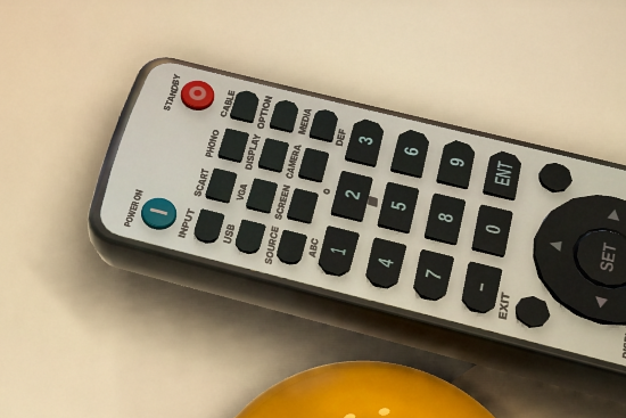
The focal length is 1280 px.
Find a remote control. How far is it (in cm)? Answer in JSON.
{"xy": [262, 218], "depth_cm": 26.6}
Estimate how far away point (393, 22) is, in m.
0.31
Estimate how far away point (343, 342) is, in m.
0.28
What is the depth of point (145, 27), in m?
0.31
